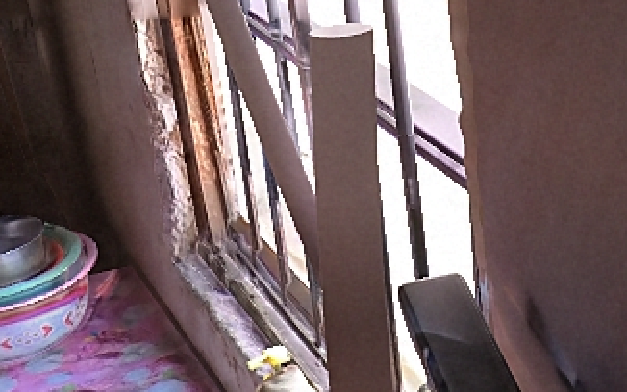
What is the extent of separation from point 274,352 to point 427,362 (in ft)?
2.007

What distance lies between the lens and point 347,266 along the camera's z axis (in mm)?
1105

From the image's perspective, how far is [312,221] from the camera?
112.6cm

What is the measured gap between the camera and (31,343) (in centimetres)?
250.9

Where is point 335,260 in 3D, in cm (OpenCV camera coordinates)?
(1.5, 4.5, 110.4)

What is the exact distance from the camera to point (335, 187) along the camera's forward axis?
108.2 centimetres

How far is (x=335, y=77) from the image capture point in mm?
1051

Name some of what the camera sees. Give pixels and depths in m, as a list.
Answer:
- enamel basin (2, 335): 2.479 m

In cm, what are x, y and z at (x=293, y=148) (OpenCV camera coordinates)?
(-1.4, -3.3, 110.9)

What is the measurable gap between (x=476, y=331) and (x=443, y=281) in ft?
0.192

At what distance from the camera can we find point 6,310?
2.461m

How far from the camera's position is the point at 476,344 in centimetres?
120.3

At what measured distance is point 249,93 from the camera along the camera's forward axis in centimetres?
108.2
